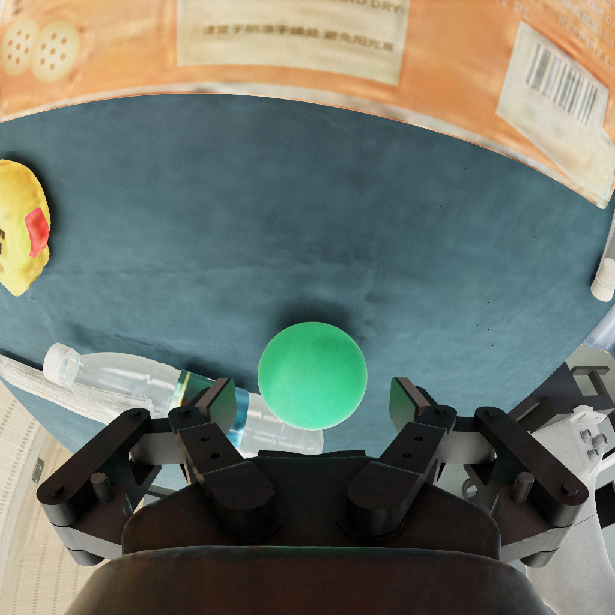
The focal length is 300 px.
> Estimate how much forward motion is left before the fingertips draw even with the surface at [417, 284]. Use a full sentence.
Moving straight along its axis, the tool tip reaches the level of the surface at [417, 284] after 25 mm.
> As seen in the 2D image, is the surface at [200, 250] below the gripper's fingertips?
No.
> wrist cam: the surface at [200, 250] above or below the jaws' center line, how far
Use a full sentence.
In gripper coordinates, the vertical delta from the gripper's pointing axis to the surface at [200, 250] is 73 mm up.
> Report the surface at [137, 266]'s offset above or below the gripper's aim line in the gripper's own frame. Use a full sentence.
In the gripper's frame, the surface at [137, 266] sits relative to its pointing line, up or down, at 66 mm up.
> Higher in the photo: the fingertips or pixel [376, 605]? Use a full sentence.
The fingertips are higher in the photo.
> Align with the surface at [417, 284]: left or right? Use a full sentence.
To reach the surface at [417, 284], the hand has to go right.
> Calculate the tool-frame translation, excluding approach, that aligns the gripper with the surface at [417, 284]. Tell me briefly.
Move 59 mm right and 54 mm up.
